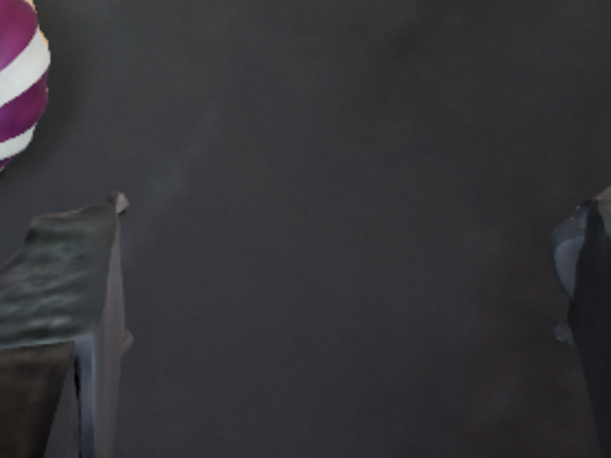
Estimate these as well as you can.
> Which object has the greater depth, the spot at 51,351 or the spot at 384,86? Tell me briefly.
I'd go with the spot at 384,86.
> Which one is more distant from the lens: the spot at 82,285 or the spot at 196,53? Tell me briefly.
The spot at 196,53 is further.
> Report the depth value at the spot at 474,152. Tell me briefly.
It's roughly 0.393 meters from the lens.
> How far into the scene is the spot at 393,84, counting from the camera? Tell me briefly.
Approximately 0.383 meters.
